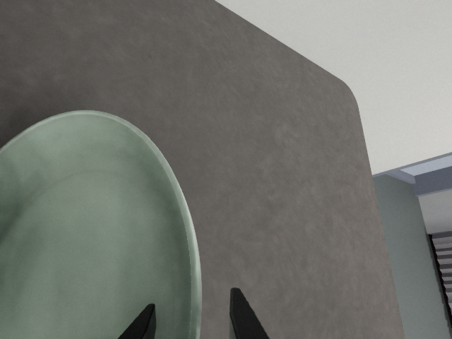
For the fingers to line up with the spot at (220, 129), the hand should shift 0.005 m right.
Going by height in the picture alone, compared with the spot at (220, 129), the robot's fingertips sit lower.
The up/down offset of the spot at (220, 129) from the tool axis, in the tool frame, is 0.020 m down.
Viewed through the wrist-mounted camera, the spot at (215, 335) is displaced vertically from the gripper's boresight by 0.184 m down.
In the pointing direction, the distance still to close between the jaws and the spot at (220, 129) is 0.311 m.
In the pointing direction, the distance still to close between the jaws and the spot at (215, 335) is 0.147 m.
